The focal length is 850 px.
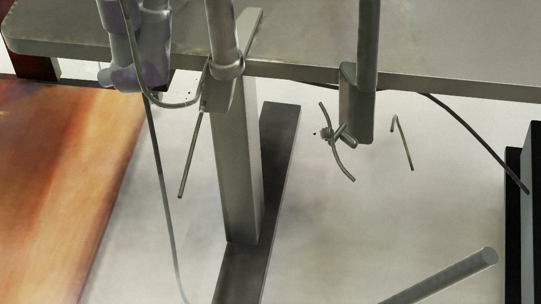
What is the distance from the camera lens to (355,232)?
1405mm

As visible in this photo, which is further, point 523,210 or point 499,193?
point 499,193

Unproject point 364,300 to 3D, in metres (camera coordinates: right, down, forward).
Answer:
(0.146, 0.230, 1.319)

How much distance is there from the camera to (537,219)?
3.939 ft

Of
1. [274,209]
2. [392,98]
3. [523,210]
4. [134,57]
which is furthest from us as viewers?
[392,98]

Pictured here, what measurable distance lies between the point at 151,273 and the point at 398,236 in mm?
407

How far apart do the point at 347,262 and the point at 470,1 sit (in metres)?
0.75

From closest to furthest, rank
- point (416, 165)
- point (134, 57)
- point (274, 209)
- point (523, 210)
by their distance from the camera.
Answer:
point (134, 57), point (523, 210), point (274, 209), point (416, 165)

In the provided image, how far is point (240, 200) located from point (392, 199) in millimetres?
325

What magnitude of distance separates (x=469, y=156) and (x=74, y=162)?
2.259 feet

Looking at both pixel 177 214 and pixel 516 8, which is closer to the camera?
pixel 516 8

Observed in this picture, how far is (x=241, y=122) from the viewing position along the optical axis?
1.11m

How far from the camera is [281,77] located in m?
0.65

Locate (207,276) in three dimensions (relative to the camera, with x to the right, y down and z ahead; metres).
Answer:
(-0.101, 0.200, 1.363)

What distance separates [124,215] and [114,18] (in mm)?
946

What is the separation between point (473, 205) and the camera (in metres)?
1.43

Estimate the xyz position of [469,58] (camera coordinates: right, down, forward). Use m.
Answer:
(0.148, -0.070, 0.632)

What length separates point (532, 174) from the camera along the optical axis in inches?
49.45

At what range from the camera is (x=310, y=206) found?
1.45 m

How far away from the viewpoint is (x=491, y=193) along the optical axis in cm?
144.3

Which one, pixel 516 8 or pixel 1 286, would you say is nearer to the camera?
pixel 516 8

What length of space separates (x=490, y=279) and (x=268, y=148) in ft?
1.41

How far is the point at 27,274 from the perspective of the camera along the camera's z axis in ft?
4.28
